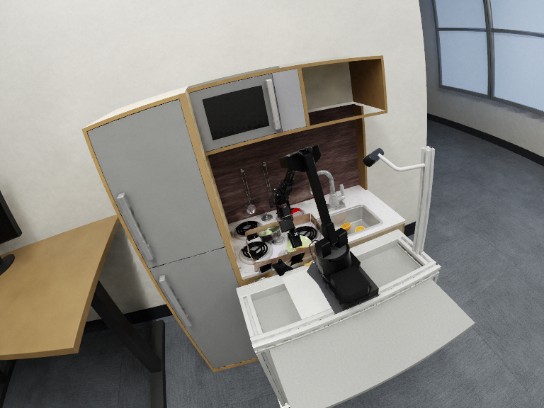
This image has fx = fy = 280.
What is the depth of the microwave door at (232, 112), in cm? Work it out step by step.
Physical span: about 25.1 cm
Edges: (196, 122), (276, 101)
Apparent span = sqrt((276 - 196)^2 + (122 - 101)^2) = 83 px
Distance = focal length * physical span / apparent span = 280 * 25.1 / 83 = 84.7 cm
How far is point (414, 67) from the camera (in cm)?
124.1
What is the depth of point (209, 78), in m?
1.05
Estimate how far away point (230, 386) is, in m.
1.11
